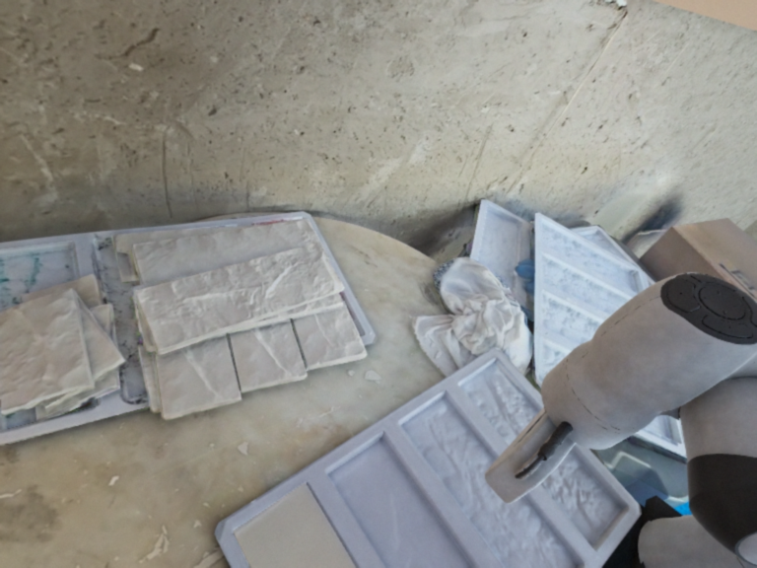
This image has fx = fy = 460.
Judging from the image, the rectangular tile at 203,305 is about 30 centimeters long.
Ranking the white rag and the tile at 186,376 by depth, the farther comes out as the white rag.
